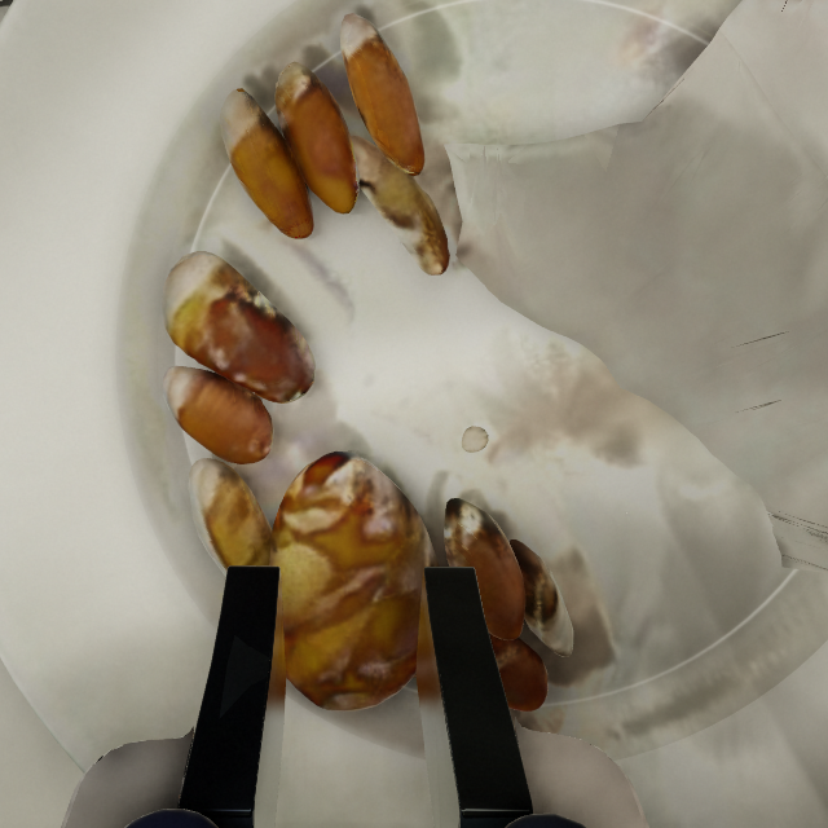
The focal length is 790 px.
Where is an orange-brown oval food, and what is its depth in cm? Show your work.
Pixel: (210, 423)
Edge pixels: (163, 385), (272, 444)
Span in pixels = sqrt((272 - 163)^2 + (444 - 385)^2) = 124 px
Actual span ≈ 2.3 cm
Distance = focal length * actual span / span in pixels = 790 * 2.3 / 124 = 14.7 cm
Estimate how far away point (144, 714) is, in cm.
13.7
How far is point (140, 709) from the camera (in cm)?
13.7
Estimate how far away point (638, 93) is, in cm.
14.5
